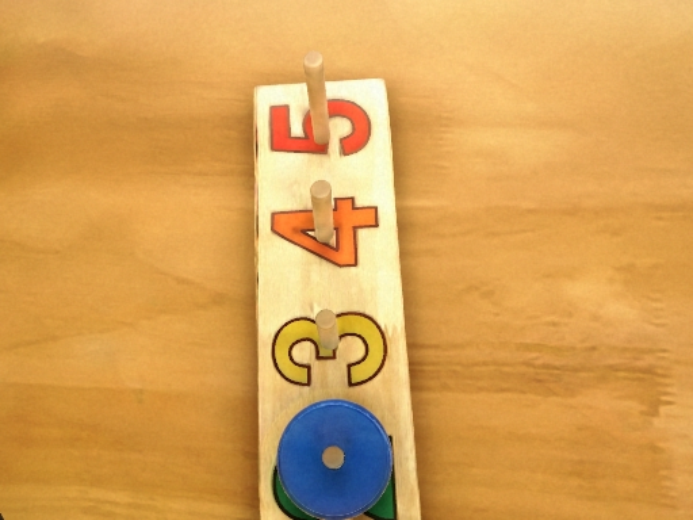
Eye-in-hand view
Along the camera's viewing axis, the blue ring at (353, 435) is 22 centimetres out.
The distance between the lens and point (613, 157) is 27 centimetres.
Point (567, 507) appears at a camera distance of 23 centimetres.
